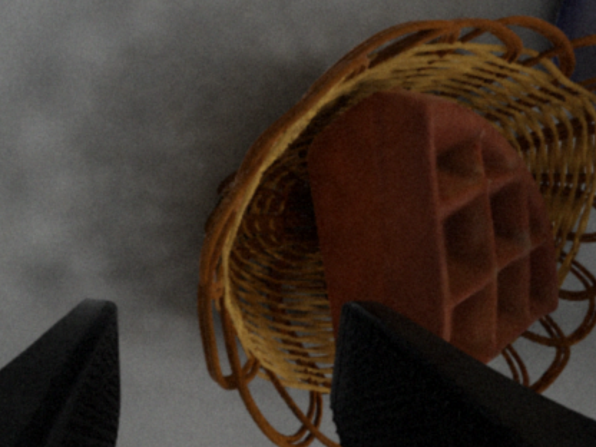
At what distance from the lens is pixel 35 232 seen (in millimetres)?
133

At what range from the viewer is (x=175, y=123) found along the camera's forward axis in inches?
5.93

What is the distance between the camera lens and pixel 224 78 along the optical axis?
15.6 cm

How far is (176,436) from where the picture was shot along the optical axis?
181 mm

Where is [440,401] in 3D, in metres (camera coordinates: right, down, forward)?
(0.014, 0.020, 0.062)

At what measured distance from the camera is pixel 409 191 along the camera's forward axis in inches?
5.47

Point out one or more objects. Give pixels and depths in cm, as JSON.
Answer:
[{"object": "yellow wicker basket", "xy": [340, 85], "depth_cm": 13.2}]

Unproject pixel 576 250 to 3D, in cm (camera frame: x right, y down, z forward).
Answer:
(10.0, 1.1, 23.5)

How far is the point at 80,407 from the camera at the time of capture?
0.190ft

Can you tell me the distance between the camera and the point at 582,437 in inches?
2.16

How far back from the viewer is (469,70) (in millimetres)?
170
